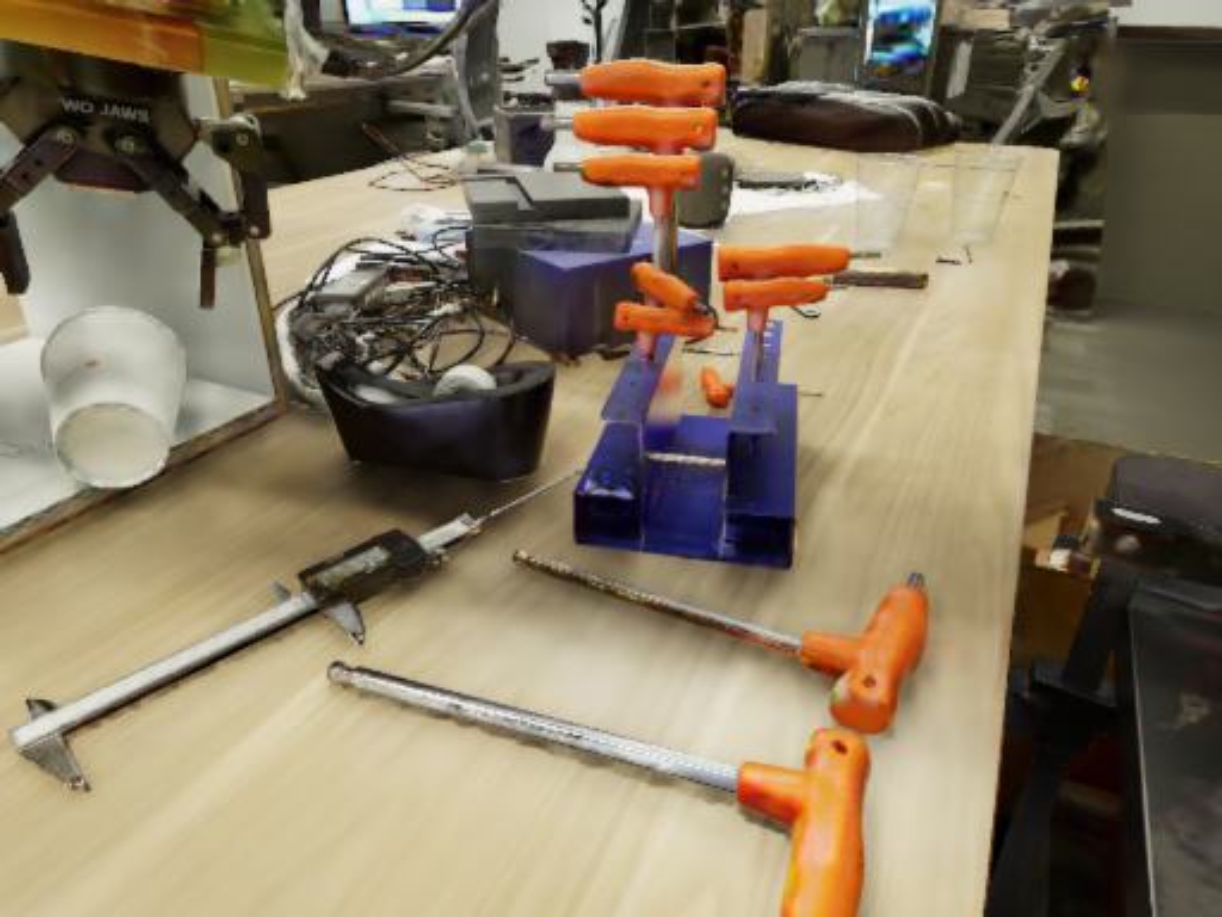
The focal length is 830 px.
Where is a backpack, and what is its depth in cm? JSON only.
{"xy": [846, 113], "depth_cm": 184.6}
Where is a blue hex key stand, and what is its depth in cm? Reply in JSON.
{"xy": [669, 502], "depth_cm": 52.5}
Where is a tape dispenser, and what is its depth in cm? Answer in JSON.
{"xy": [464, 373], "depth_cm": 54.2}
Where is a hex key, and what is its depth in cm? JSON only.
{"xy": [776, 290], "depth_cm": 46.3}
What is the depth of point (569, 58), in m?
0.855
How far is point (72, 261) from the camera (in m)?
0.666
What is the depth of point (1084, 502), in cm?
114.9
